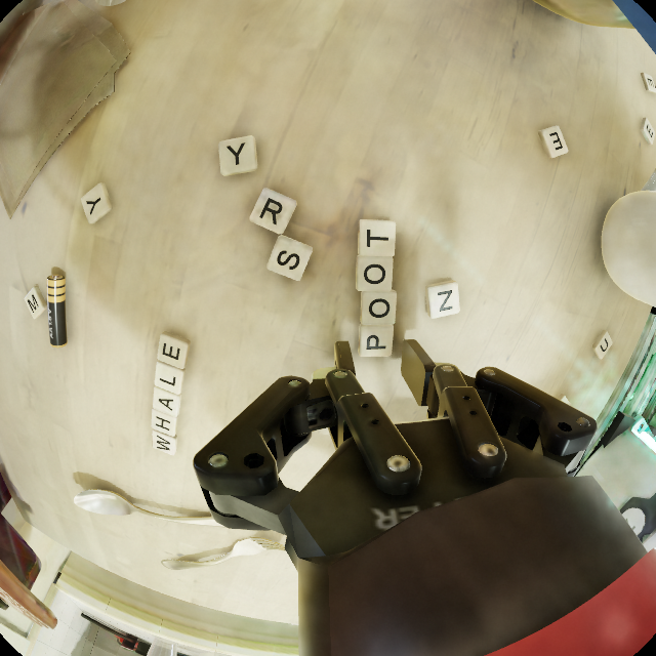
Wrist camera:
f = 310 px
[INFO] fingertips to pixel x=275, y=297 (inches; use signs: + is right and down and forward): (-2, -1, 0)
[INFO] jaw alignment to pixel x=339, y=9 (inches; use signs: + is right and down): (-1, -8)
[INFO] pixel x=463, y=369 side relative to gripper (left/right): right
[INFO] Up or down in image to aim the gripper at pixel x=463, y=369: down
